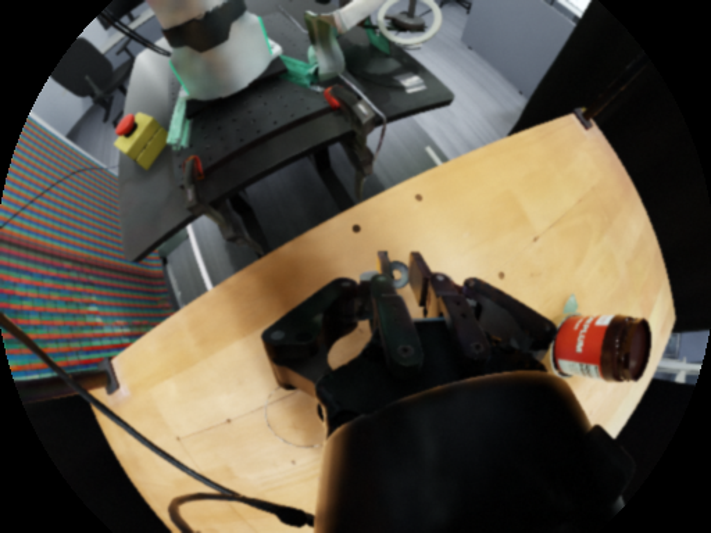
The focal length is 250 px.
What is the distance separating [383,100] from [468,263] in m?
0.263

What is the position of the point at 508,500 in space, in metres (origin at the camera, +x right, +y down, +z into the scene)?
(0.022, 0.034, 0.019)

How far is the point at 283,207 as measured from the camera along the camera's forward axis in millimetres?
1177

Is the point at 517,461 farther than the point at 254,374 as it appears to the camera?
No

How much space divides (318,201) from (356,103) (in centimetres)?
94.2

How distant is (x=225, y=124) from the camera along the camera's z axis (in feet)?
0.955

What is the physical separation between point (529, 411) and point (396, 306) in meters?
0.071

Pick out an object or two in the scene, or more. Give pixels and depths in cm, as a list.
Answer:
- ring (408, 21): 22.6 cm

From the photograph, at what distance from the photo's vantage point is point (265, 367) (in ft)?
0.767

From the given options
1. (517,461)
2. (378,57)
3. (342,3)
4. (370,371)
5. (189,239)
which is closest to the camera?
(517,461)

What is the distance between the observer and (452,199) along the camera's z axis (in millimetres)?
267

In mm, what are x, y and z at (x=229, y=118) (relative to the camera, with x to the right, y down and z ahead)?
(-188, -221, 293)

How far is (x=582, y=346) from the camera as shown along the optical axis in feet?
0.549

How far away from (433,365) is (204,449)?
32.0 centimetres

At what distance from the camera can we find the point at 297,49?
326mm

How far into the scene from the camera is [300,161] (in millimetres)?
1225

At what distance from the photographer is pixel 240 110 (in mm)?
296

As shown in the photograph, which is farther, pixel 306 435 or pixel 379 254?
pixel 306 435
